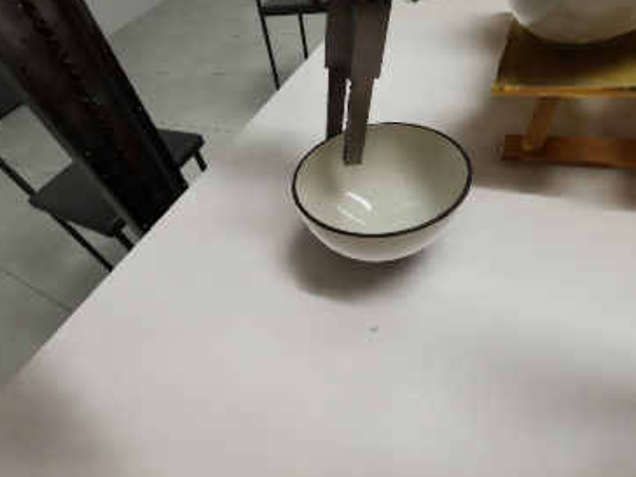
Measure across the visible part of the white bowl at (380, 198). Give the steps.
True size ≈ 11.0 cm
Edges: (291, 191), (469, 191)
Apparent size = 469 − 291 = 178 px
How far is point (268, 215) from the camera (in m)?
0.315
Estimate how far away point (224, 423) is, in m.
0.212
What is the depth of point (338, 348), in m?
0.224
